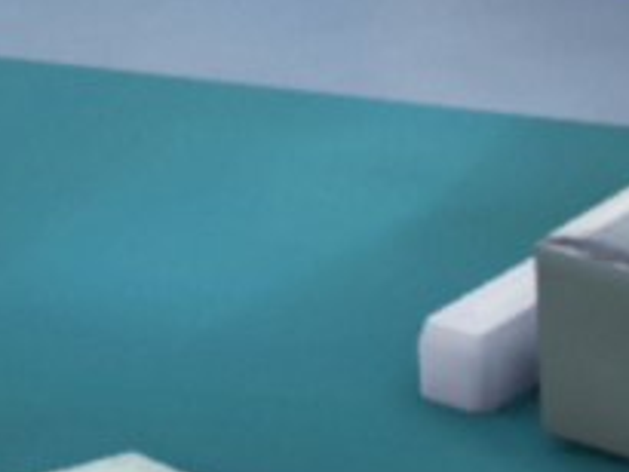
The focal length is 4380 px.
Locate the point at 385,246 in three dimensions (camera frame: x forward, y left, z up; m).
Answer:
(1.356, -0.022, -0.003)

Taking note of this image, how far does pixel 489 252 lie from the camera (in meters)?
1.348

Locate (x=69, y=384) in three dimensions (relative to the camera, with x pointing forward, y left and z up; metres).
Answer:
(1.278, 0.072, -0.043)

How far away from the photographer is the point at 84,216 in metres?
1.391

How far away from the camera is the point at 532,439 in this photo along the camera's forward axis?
122.9 cm

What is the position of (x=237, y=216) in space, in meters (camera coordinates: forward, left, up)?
(1.384, 0.024, 0.006)

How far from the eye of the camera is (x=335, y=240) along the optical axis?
136.2cm

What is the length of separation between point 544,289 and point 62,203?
0.795ft

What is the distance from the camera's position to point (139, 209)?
1.393 meters

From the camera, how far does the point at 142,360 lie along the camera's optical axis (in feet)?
4.235

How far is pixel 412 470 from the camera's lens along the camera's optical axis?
1216 millimetres

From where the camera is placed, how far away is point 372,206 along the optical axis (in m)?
1.385

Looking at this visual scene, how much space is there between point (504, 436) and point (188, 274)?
0.153 metres

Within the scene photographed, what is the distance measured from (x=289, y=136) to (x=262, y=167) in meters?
0.026

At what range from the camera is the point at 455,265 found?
1.341 metres
